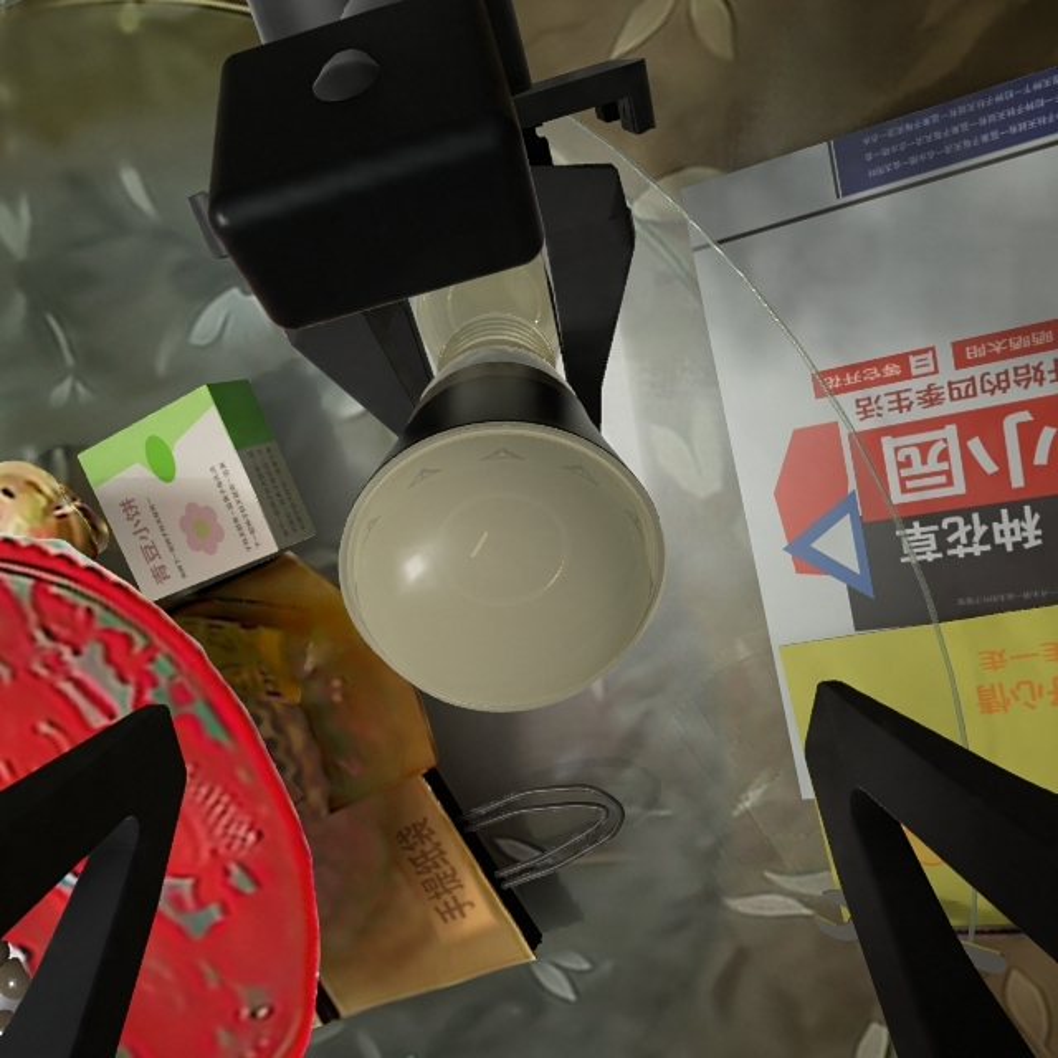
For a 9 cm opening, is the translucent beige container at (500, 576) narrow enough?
Yes
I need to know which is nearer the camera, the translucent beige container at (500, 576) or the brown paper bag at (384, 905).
The translucent beige container
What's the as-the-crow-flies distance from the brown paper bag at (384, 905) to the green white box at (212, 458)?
About 26 cm
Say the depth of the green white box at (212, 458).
About 40 cm
